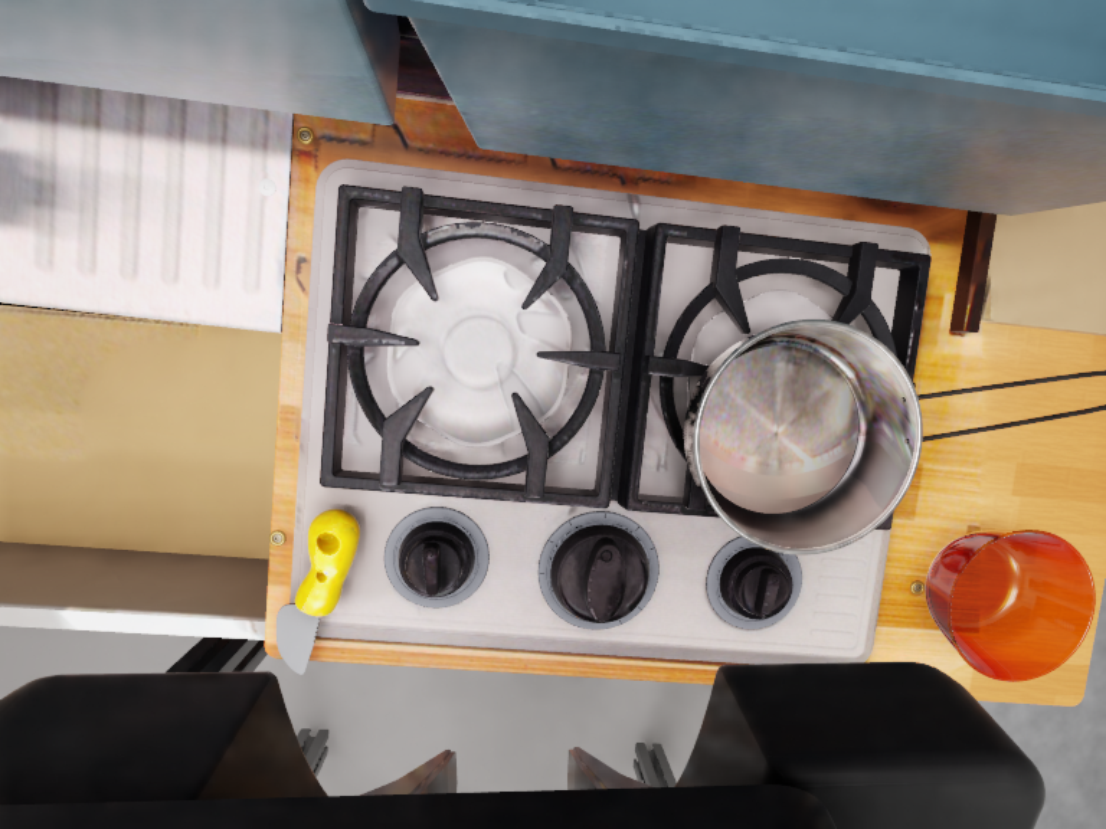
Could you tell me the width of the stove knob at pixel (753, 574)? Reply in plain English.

The physical width of the stove knob at pixel (753, 574) comes out to 3.5 centimeters.

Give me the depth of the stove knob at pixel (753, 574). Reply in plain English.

The camera is separated from the stove knob at pixel (753, 574) by 29.4 centimeters.

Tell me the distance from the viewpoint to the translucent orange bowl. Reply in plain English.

The depth of the translucent orange bowl is 32.1 centimeters.

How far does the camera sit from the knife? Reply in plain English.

From the lens, the knife is about 27.2 centimeters away.

